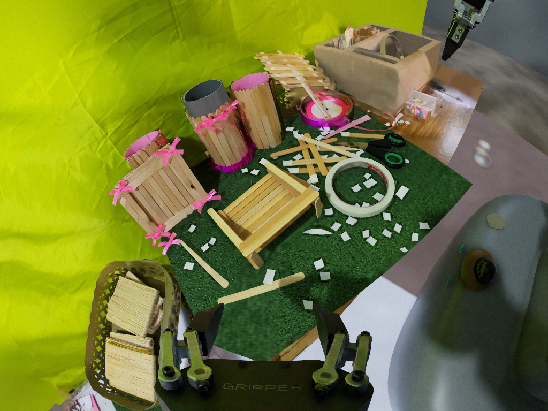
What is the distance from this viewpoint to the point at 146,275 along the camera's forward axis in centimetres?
41.5

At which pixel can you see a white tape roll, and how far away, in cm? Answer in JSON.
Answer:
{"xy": [382, 206], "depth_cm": 28.0}

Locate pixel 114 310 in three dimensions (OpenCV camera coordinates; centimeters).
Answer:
(-29.4, 19.3, 34.3)

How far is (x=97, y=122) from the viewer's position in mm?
264

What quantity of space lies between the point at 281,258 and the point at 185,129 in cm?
27.6

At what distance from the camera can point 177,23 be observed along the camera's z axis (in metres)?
0.251

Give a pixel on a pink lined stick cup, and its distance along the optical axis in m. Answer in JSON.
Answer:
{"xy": [252, 105], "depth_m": 0.325}

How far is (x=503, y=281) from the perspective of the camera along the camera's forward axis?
8.86 inches

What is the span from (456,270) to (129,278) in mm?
568

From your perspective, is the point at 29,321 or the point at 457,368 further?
the point at 29,321

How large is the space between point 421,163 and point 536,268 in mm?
273

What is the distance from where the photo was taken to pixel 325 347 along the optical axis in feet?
0.433

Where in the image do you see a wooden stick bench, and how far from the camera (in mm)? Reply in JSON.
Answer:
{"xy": [260, 201], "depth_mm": 334}

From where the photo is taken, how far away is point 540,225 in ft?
0.779

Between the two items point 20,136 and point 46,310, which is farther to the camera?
point 46,310

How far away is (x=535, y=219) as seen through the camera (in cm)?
24.8

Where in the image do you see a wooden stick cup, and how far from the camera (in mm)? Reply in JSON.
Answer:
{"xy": [225, 132], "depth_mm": 330}

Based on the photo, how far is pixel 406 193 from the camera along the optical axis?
292 mm

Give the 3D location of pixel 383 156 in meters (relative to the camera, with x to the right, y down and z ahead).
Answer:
(0.164, -0.073, 0.327)

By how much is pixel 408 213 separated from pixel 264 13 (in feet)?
1.344

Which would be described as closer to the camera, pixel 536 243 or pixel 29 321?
pixel 536 243
